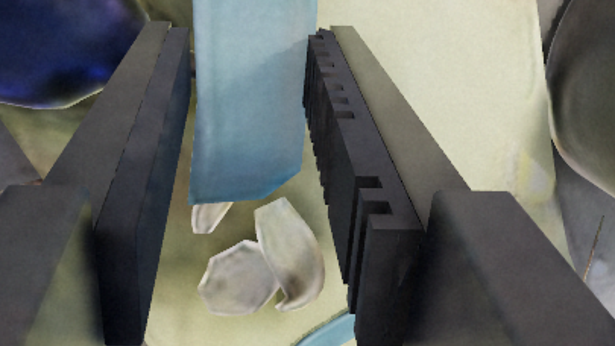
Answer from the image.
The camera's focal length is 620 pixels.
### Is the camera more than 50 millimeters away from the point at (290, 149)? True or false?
True.

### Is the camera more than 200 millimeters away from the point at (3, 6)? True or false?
False.

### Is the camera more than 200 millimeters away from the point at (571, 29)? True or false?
False.

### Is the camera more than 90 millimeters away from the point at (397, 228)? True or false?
False.

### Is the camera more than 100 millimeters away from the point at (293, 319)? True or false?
True.

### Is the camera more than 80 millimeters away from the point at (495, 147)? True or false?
True.

